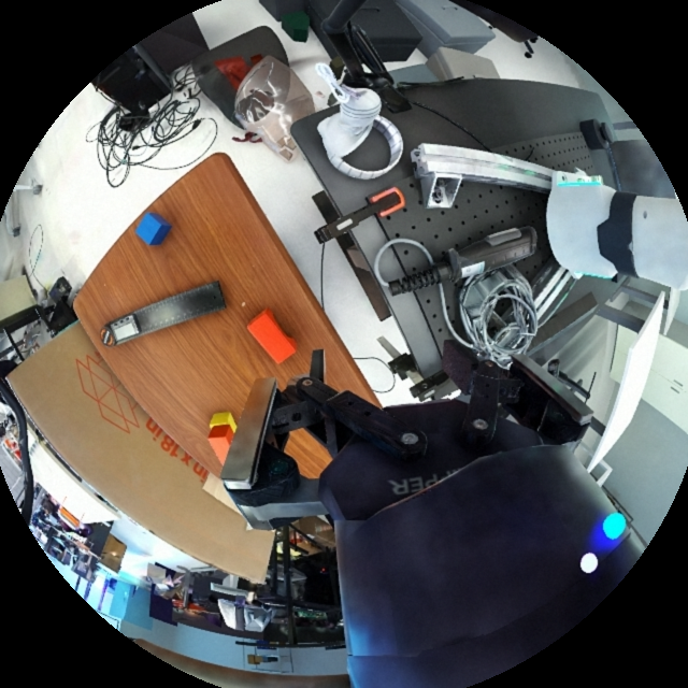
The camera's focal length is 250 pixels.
From where this photo was taken, how far away is the orange arch block at [261, 327]? Answer in a sentence. Seen from the camera, the orange arch block at [261, 327] lies at a depth of 27.8 cm.
What's the distance from my viewpoint to the surface at [334, 133]? Answer in a sentence. In camera coordinates, the surface at [334, 133] has a depth of 20.7 cm.
Does the blue block at [154, 233] lie beyond 10 cm of the camera? yes
Looking at this photo, is the angle ruler at [192, 304] farther from the camera than the white rounded gadget at [354, 132]? yes
What's the depth of the dark grey handheld controller at [478, 261] in this frame? Answer in a sentence. The z-distance from the camera to the dark grey handheld controller at [478, 261] is 28.7 cm.
Please report the distance between the lens and the surface at [474, 571]. Answer in a sentence. From the look of it, the surface at [474, 571] is 2.2 cm from the camera.
